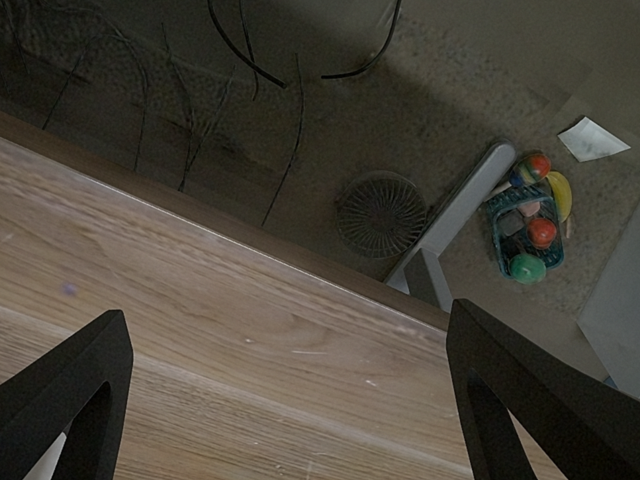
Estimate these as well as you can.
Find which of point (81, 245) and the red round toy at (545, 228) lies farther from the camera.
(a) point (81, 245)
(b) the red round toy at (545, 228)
(b) the red round toy at (545, 228)
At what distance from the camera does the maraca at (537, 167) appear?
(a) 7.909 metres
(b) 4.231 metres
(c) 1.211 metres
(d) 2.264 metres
(c) 1.211 metres
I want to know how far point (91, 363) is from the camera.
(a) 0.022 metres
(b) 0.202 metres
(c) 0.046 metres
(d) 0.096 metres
(d) 0.096 metres
